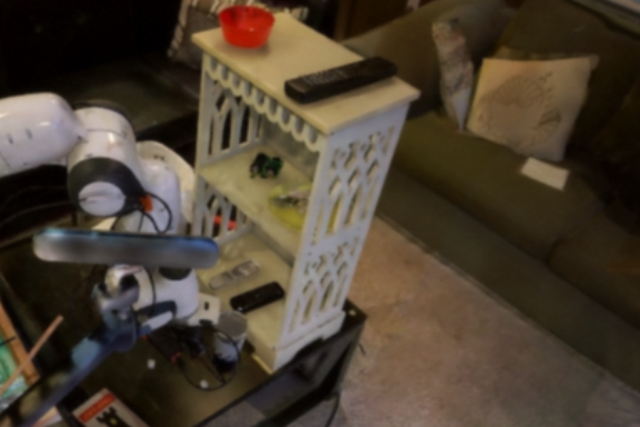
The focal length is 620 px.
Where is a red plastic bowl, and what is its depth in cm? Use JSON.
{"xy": [256, 22], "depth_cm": 133.9}
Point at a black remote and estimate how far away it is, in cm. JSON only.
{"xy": [369, 69], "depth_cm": 122.1}
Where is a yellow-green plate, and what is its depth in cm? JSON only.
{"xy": [295, 221], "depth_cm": 143.9}
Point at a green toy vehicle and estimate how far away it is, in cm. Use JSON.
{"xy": [261, 165], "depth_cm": 152.1}
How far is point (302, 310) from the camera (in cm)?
153.8
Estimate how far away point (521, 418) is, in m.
2.091
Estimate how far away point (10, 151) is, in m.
0.913
